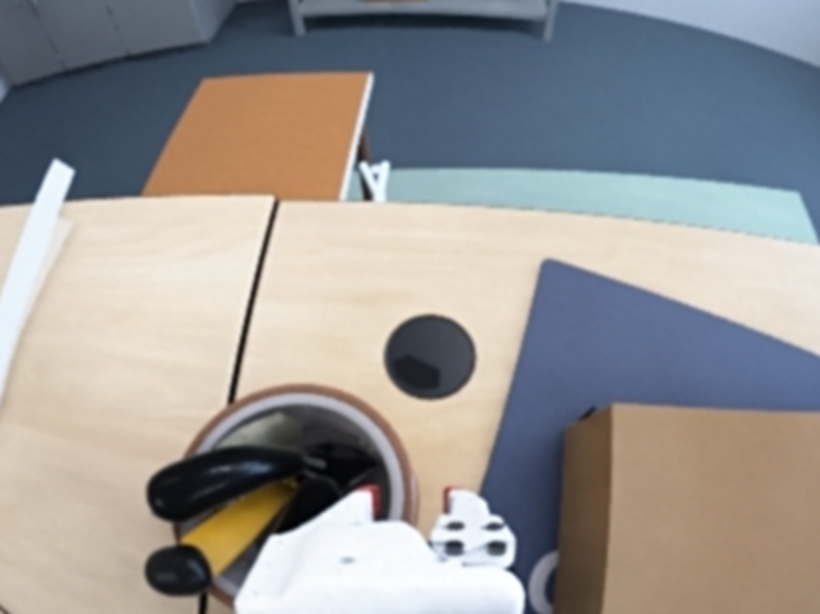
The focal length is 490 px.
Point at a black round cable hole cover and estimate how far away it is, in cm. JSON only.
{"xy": [415, 353], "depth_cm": 28.8}
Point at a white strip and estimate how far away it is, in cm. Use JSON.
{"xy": [31, 279], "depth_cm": 32.2}
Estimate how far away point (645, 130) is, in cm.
142.7
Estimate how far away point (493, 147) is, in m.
1.382
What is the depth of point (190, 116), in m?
0.823
